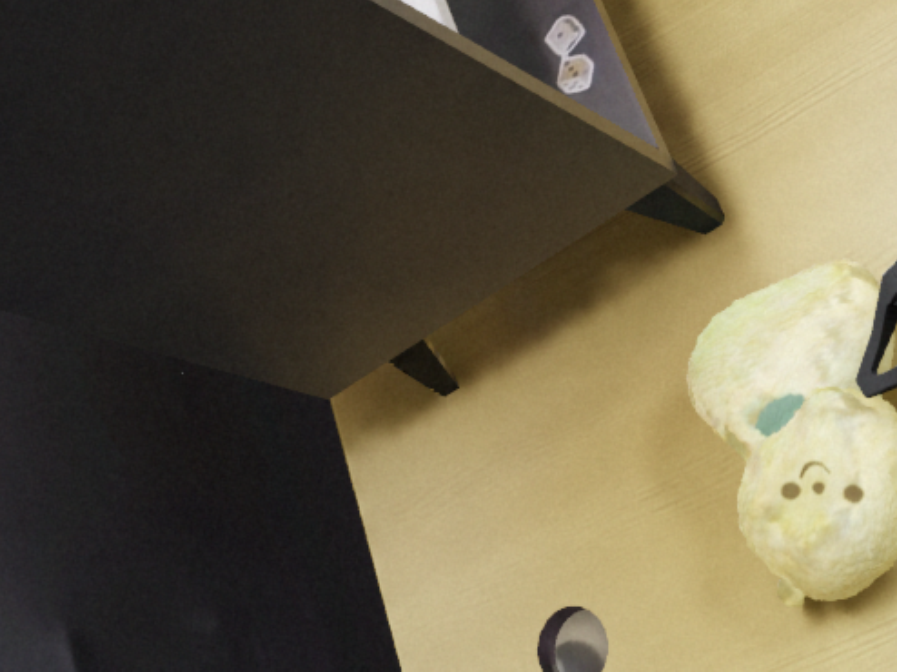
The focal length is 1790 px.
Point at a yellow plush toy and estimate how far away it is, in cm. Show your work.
Location: (828, 458)
Endpoints: (770, 285), (849, 597)
Span in pixels = √((849 − 770)² + (597 − 285)²) = 322 px
True span ≈ 20.3 cm
Distance = focal length × true span ÷ span in pixels = 1790 × 20.3 ÷ 322 = 112.8 cm
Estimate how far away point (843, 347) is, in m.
1.115
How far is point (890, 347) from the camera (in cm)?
113.0
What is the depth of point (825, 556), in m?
1.093
